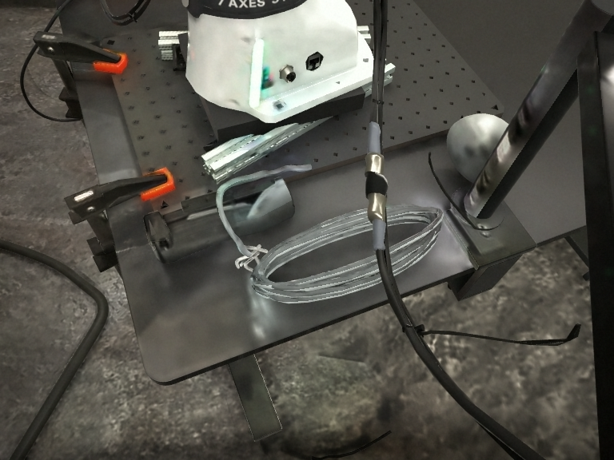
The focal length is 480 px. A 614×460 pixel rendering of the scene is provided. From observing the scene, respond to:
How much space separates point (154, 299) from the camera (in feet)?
1.52

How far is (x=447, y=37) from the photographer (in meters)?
0.71

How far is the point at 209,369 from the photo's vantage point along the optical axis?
440mm

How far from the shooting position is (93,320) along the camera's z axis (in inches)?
47.64

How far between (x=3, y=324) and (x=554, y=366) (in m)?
1.40

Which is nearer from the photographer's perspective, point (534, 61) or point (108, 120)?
point (108, 120)

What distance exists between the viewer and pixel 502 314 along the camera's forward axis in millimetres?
1289

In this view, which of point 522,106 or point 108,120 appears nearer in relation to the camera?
point 522,106

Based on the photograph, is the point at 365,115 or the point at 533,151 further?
the point at 365,115

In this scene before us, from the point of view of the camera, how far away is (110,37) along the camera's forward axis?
65.7 cm

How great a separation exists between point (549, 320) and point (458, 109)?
91.6 centimetres

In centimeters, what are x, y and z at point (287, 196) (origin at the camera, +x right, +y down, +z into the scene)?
(-2.0, -3.5, 49.3)

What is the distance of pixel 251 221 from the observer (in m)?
0.48

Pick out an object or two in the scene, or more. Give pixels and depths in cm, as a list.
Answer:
- black chair [80,353]: 113.5 cm

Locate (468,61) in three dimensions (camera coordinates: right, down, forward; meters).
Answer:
(0.231, -0.243, 0.683)

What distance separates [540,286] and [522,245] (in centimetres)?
94.9

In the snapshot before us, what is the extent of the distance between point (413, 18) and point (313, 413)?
869 mm

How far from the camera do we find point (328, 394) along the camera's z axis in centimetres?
114.9
